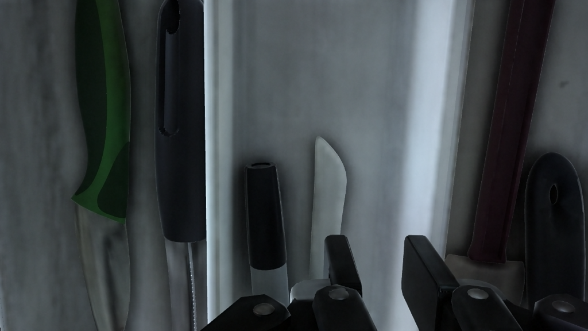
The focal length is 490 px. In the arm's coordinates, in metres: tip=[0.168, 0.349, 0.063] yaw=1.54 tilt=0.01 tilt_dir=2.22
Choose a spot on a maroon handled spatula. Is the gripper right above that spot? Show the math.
Maroon handled spatula: at (527, 52)
Where the gripper would land: (342, 193)
Error right in the picture ≈ 0.084 m
Error up in the picture ≈ 0.069 m
Picture right, in the arm's axes = (cos(yaw), sin(yaw)) = (cos(1.54), sin(1.54)) = (0.031, 1.000)
Picture up, in the arm's axes = (-sin(yaw), cos(yaw)) = (-1.000, 0.031)
Move = error right * picture right + error up * picture up = 0.084 * (0.031, 1.000) + 0.069 * (-1.000, 0.031) = (-0.066, 0.086) m
New position = tip + move = (0.168, 0.349) + (-0.066, 0.086) = (0.102, 0.435) m
Distance to move = sqrt((-0.066)^2 + 0.086^2) = 0.108 m
Lined up (within 0.02 m)? 0.108 >= 0.02, so no
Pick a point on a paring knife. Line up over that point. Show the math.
Paring knife: at (335, 170)
Where the gripper would land: (342, 193)
Error right in the picture ≈ -0.004 m
Error up in the picture ≈ 0.011 m
Picture right, in the arm's axes = (cos(yaw), sin(yaw)) = (cos(1.54), sin(1.54)) = (0.031, 1.000)
Picture up, in the arm's axes = (-sin(yaw), cos(yaw)) = (-1.000, 0.031)
Move = error right * picture right + error up * picture up = -0.004 * (0.031, 1.000) + 0.011 * (-1.000, 0.031) = (-0.011, -0.004) m
New position = tip + move = (0.168, 0.349) + (-0.011, -0.004) = (0.157, 0.345) m
Distance to move = sqrt((-0.011)^2 + (-0.004)^2) = 0.012 m
Lined up before moving (within 0.02 m)? 0.012 < 0.02, so yes
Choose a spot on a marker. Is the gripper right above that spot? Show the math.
Marker: at (262, 247)
Where the gripper would land: (342, 193)
Error right in the picture ≈ -0.039 m
Error up in the picture ≈ -0.025 m
Picture right, in the arm's axes = (cos(yaw), sin(yaw)) = (cos(1.54), sin(1.54)) = (0.031, 1.000)
Picture up, in the arm's axes = (-sin(yaw), cos(yaw)) = (-1.000, 0.031)
Move = error right * picture right + error up * picture up = -0.039 * (0.031, 1.000) + (-0.025) * (-1.000, 0.031) = (0.024, -0.040) m
New position = tip + move = (0.168, 0.349) + (0.024, -0.040) = (0.192, 0.309) m
Distance to move = sqrt(0.024^2 + (-0.040)^2) = 0.047 m
Lined up (within 0.02 m)? 0.047 >= 0.02, so no
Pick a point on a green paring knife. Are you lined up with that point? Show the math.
Green paring knife: at (92, 224)
Where the gripper would land: (342, 193)
Error right in the picture ≈ -0.124 m
Error up in the picture ≈ -0.018 m
Picture right, in the arm's axes = (cos(yaw), sin(yaw)) = (cos(1.54), sin(1.54)) = (0.031, 1.000)
Picture up, in the arm's axes = (-sin(yaw), cos(yaw)) = (-1.000, 0.031)
Move = error right * picture right + error up * picture up = -0.124 * (0.031, 1.000) + (-0.018) * (-1.000, 0.031) = (0.014, -0.125) m
New position = tip + move = (0.168, 0.349) + (0.014, -0.125) = (0.182, 0.224) m
Distance to move = sqrt(0.014^2 + (-0.125)^2) = 0.126 m
Lined up (within 0.02 m)? 0.126 >= 0.02, so no
